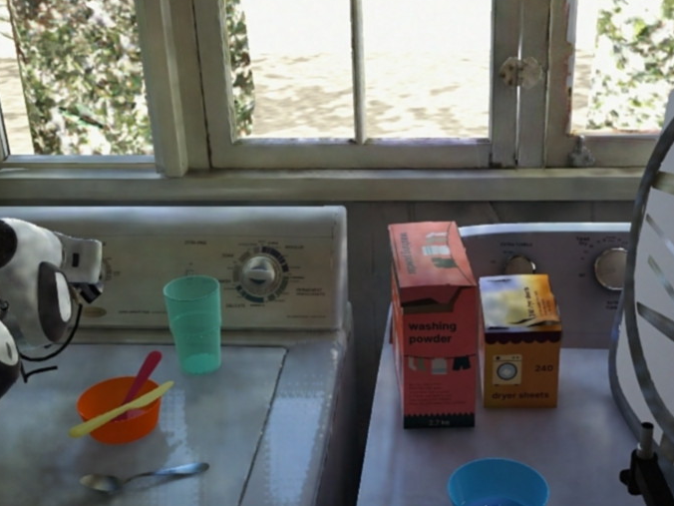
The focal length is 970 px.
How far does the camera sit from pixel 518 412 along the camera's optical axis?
1.387m

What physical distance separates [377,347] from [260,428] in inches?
24.29

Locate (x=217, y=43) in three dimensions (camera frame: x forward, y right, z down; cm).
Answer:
(176.7, -21.8, -38.3)

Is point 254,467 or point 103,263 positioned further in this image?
point 103,263

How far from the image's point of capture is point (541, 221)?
180.8cm

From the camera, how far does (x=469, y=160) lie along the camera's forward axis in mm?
1802

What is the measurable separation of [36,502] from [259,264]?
530 mm

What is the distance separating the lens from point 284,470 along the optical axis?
4.241ft

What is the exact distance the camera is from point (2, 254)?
49.64 inches

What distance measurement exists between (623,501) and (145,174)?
42.90 inches

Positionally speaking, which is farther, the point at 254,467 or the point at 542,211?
the point at 542,211

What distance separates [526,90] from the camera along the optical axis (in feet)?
5.697

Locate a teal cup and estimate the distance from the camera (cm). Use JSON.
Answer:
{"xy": [200, 334], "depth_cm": 148.5}

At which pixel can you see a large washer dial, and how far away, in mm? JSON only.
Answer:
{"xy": [253, 267], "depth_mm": 1600}

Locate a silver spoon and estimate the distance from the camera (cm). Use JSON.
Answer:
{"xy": [110, 484], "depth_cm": 128.1}

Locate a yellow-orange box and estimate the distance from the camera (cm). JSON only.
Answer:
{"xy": [517, 350], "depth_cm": 135.8}

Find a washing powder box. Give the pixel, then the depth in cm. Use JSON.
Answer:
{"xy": [450, 299], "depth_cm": 128.0}

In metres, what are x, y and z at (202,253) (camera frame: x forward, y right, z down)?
(1.628, -0.225, 0.002)

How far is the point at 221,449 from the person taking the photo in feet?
4.407

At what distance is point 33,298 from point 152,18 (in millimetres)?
647

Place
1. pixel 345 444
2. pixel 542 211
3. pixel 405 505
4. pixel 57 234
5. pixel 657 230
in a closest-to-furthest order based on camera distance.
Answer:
pixel 405 505, pixel 657 230, pixel 57 234, pixel 345 444, pixel 542 211

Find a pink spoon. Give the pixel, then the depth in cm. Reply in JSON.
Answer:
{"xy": [155, 357], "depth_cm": 144.6}

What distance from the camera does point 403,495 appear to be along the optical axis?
4.042 ft
